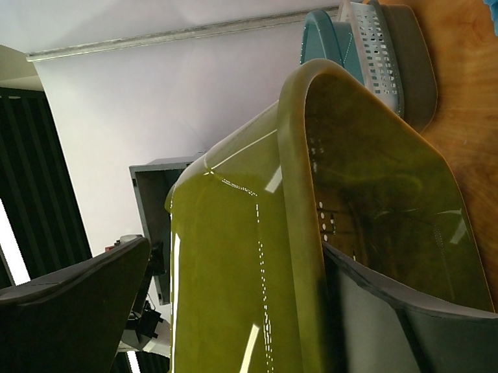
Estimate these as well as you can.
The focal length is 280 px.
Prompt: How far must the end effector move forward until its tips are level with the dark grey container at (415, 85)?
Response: 31.7 centimetres

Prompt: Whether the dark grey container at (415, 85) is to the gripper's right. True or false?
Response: True

